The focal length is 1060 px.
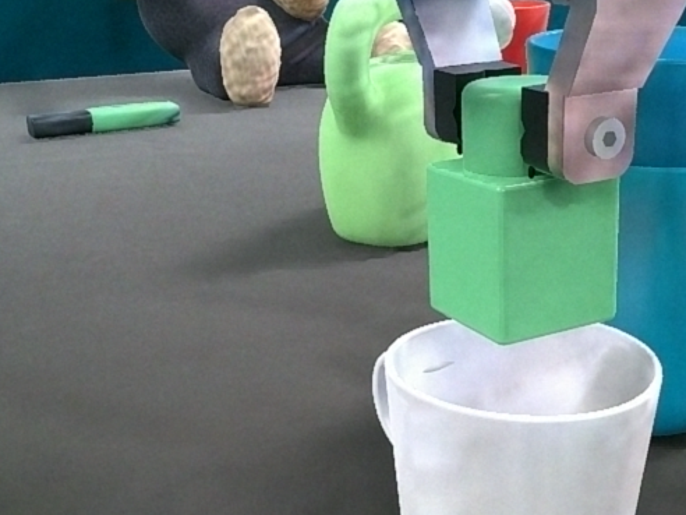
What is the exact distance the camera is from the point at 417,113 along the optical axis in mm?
478

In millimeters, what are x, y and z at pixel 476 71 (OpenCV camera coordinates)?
(30, -41, 238)

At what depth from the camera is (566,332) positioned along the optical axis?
0.27 m

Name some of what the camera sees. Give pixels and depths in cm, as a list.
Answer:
- green highlighter (140, 117): 77.9 cm

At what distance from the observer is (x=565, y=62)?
0.651 feet

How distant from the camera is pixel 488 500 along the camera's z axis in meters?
0.22

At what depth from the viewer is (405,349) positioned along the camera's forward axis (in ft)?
0.84

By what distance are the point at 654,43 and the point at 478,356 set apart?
10.1 centimetres

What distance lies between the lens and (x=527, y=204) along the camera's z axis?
0.22 meters

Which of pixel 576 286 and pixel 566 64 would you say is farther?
pixel 576 286

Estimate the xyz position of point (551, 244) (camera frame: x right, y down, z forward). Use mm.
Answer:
(44, -3, 223)

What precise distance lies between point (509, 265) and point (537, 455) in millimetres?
40

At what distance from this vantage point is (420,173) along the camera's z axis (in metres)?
0.48

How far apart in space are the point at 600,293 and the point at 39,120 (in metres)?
0.59

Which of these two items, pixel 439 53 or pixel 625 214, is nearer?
pixel 439 53

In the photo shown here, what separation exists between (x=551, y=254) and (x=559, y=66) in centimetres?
4.2

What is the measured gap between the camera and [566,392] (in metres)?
0.27

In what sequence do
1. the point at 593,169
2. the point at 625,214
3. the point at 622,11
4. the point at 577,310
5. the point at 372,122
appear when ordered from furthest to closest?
the point at 372,122
the point at 625,214
the point at 577,310
the point at 593,169
the point at 622,11
